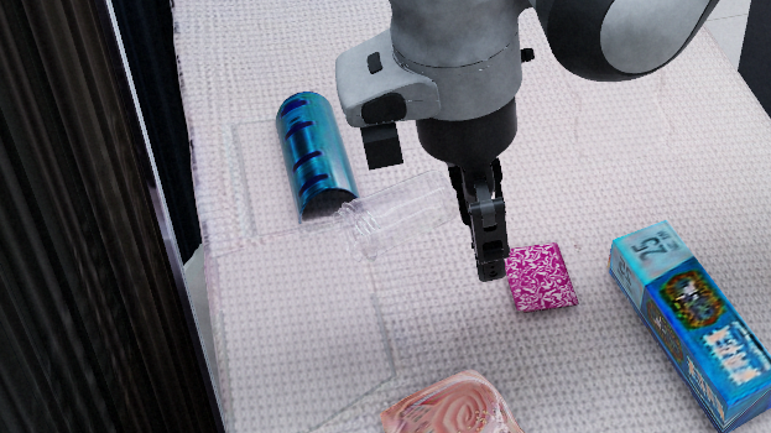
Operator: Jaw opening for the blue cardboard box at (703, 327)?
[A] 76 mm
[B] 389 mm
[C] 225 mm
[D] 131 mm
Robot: A
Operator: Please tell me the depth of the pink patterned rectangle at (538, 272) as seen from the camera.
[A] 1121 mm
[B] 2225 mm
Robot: A
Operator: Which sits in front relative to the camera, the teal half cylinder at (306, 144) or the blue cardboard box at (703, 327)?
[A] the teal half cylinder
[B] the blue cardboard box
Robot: B
